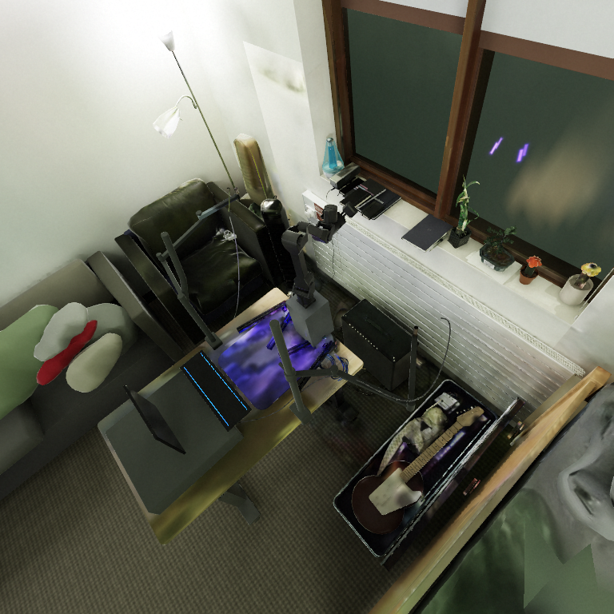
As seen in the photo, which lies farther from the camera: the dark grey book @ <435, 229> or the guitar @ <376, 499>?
the guitar

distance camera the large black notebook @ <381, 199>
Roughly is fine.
~1.9 m

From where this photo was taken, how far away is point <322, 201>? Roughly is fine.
~2.3 m

